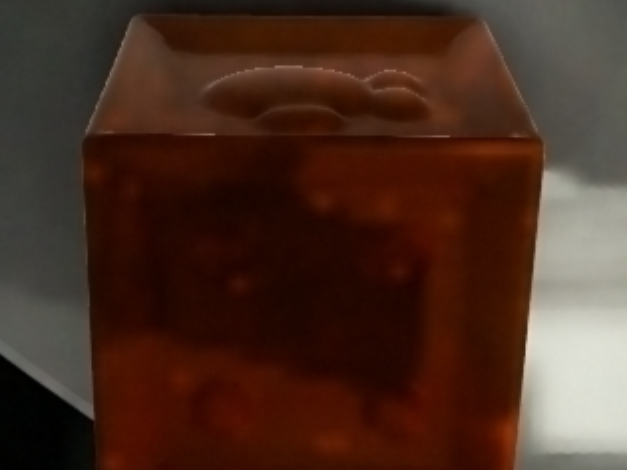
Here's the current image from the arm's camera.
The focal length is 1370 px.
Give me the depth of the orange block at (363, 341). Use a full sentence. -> The depth of the orange block at (363, 341) is 17.2 centimetres.
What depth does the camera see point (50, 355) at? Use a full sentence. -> Seen from the camera, point (50, 355) lies at a depth of 22.9 centimetres.
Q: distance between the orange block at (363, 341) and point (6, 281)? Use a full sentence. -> distance from the orange block at (363, 341) to point (6, 281) is roughly 7.7 centimetres
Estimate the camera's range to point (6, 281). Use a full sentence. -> The depth at point (6, 281) is 22.4 centimetres.
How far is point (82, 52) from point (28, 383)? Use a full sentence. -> The segment joining point (82, 52) and point (28, 383) has a length of 90.1 centimetres.
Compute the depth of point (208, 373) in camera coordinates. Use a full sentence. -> The z-distance from the camera to point (208, 373) is 17.3 centimetres.
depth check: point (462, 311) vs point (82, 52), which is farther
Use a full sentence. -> Of point (462, 311) and point (82, 52), the one farther from the camera is point (82, 52).
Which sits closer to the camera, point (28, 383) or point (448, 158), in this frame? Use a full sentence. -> Between point (28, 383) and point (448, 158), the one that comes first in depth is point (448, 158).
